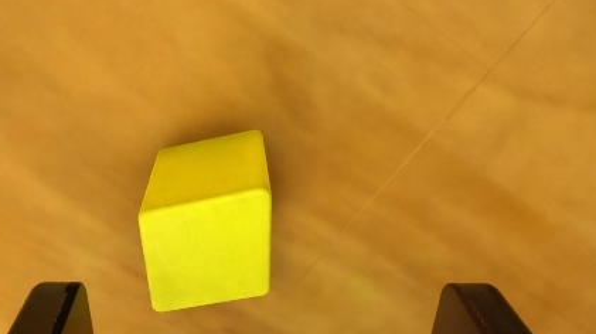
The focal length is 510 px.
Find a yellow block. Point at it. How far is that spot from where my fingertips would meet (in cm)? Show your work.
Where the fingertips would meet: at (261, 310), depth ≈ 8.6 cm
Yellow block: at (230, 211), depth ≈ 10.8 cm
Forward = object depth - fingertip depth = 10.8 - 8.6 = 2.2 cm
Right of the fingertips ≈ -0.5 cm
Down from the fingertips ≈ -1.7 cm
Straight-line distance = √(forward² + right² + down²) = √(2.2² + (-0.5)² + (-1.7)²) = 2.8 cm
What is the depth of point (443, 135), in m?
0.14
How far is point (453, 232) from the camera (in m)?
0.15
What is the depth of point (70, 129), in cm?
13.6
